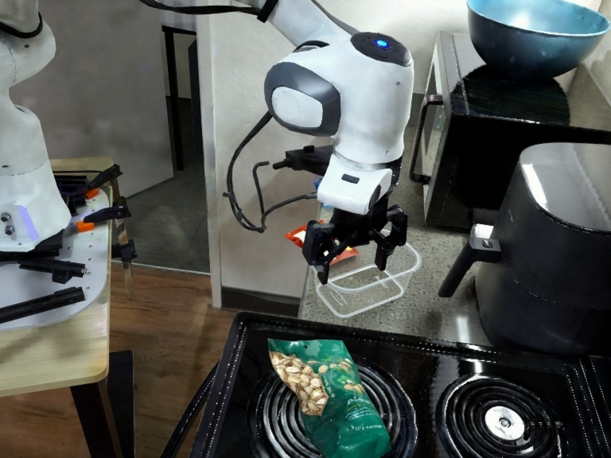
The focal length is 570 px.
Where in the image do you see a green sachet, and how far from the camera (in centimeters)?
(343, 397), 71.7 centimeters

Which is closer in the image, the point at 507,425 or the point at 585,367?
the point at 507,425

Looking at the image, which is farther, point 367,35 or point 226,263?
point 226,263

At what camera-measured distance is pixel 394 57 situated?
60.8 cm

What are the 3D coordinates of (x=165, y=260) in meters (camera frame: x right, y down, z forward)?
(-0.586, 0.132, 2.385)

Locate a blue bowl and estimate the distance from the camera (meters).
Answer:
(505, 42), 1.099 meters

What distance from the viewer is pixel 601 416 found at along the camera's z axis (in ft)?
2.605

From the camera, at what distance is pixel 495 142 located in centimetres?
107.0

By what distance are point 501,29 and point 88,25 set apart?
1673mm

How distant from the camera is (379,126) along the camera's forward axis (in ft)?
2.094

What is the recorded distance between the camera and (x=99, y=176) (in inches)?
50.60

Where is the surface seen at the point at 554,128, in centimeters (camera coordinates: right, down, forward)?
(45.8, -18.5, 103.8)

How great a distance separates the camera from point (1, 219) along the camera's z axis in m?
1.025

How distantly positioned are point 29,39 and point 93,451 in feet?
2.956

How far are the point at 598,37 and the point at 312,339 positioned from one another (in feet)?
2.631

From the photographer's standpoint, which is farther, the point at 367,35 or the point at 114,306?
the point at 114,306

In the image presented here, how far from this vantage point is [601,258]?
2.553 feet

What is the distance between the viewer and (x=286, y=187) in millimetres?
1812

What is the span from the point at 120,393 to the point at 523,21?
150.8cm
